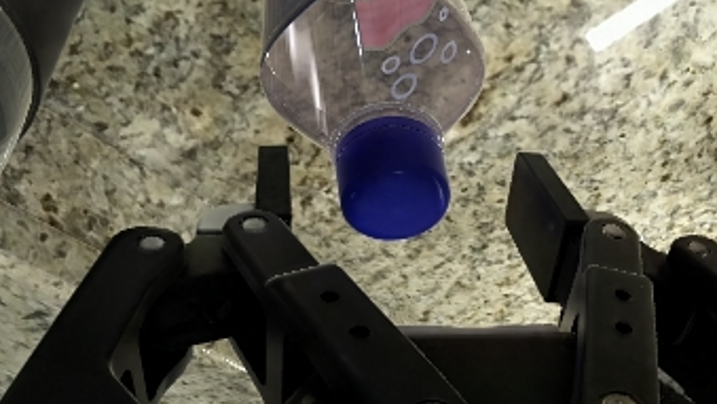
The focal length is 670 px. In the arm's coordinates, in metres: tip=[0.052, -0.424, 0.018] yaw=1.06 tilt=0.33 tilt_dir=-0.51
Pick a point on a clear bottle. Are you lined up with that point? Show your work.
Clear bottle: at (375, 15)
Spot straight below the gripper: (371, 29)
Error right in the image: about -0.005 m
Error up in the image: about 0.025 m
Image right, in the arm's axes = (cos(yaw), sin(yaw)) = (cos(1.06), sin(1.06)) = (0.489, 0.872)
Image up, in the arm's axes = (-sin(yaw), cos(yaw)) = (-0.872, 0.489)
Move = error right * image right + error up * image up = -0.005 * (0.489, 0.872) + 0.025 * (-0.872, 0.489) = (-0.024, 0.008) m
New position = tip + move = (0.052, -0.424) + (-0.024, 0.008) = (0.028, -0.416) m
Length of the move = sqrt((-0.024)^2 + 0.008^2) = 0.025 m
Lined up (within 0.02 m)? 0.025 >= 0.02, so no
